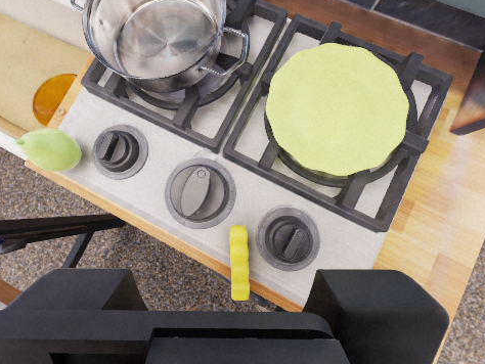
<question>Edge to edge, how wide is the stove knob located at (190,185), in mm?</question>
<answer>45 mm</answer>
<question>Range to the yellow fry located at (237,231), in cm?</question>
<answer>16 cm</answer>
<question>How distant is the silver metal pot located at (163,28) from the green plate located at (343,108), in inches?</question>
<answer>6 in</answer>
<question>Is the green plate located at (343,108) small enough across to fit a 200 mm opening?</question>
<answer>yes</answer>
